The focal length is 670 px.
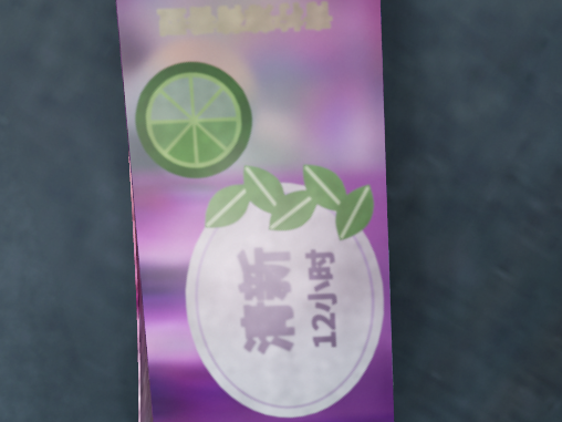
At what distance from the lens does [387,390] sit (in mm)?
146

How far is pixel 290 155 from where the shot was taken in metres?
0.142

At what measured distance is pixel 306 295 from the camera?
5.67 inches

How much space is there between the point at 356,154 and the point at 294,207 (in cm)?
1.7

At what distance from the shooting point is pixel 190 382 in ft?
0.474

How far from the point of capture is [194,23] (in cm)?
13.9

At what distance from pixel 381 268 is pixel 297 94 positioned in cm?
4.1

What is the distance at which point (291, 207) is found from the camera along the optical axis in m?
0.143

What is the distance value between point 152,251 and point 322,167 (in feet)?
0.133

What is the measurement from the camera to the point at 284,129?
0.142 meters

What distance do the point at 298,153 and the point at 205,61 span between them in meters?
0.027

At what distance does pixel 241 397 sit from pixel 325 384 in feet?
0.061

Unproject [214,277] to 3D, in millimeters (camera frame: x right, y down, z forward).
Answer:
(-14, 14, 143)

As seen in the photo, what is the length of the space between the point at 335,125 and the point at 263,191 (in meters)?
0.020

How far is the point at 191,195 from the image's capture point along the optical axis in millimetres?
142

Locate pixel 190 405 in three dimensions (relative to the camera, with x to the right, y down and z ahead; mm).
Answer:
(-20, 43, 145)

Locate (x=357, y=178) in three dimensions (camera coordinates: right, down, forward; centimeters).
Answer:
(1.6, -0.7, 14.3)

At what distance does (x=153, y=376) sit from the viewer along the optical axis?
0.144m
